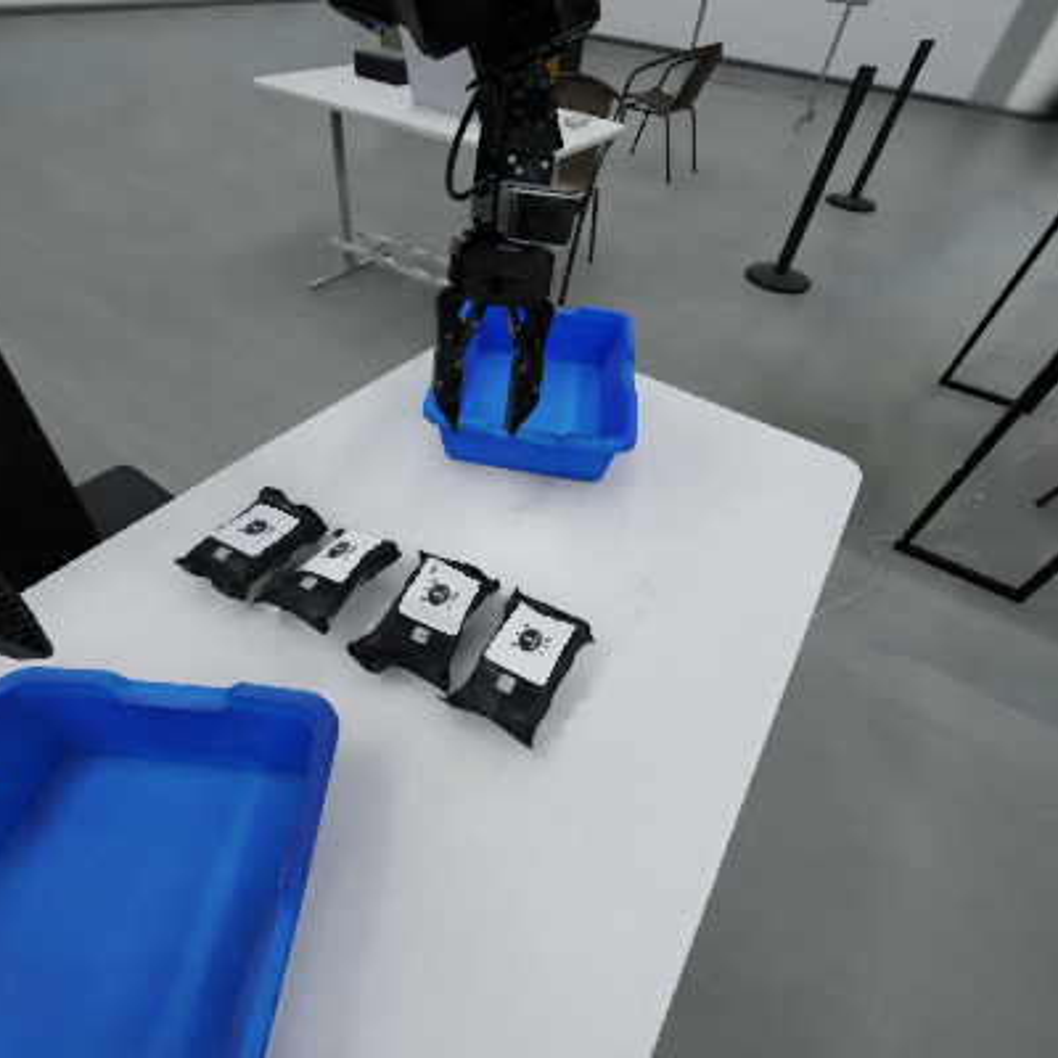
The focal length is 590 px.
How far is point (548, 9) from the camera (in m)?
0.410
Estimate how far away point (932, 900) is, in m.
1.107
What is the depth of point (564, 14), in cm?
44.1
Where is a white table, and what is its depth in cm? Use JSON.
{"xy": [371, 101], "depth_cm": 198.5}
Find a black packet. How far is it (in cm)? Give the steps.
Pixel: (440, 588)
Edges: (399, 666), (450, 561)
Apparent span = √((450 - 399)² + (666 - 561)²) = 117 px
Physical span ≈ 10.5 cm
Distance = focal length · physical span / apparent span = 590 · 10.5 / 117 = 52.9 cm
